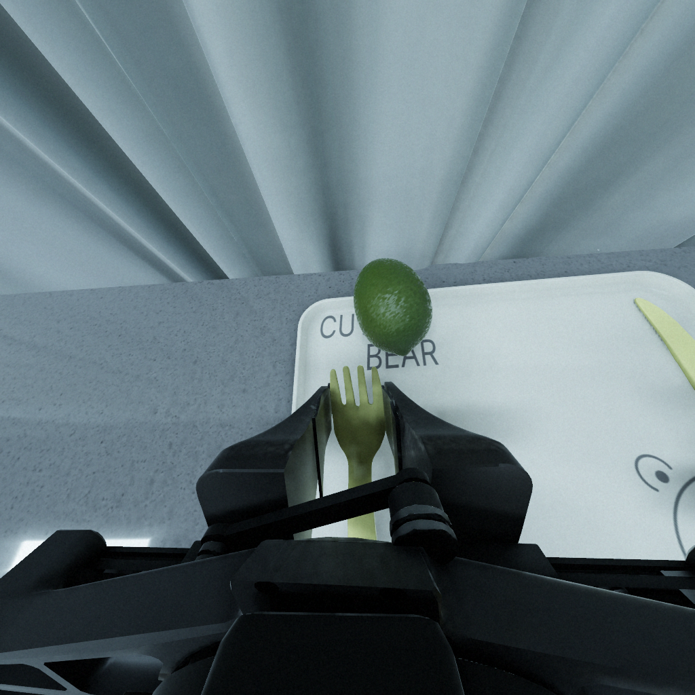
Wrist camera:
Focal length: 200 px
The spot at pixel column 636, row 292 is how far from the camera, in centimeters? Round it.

20 centimeters

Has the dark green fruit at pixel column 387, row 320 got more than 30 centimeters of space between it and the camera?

no

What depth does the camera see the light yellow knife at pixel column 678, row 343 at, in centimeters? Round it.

18 centimeters

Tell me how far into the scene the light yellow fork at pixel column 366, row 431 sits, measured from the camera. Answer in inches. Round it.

4 inches

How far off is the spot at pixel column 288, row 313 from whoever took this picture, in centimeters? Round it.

23 centimeters

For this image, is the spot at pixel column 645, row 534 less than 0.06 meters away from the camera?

no

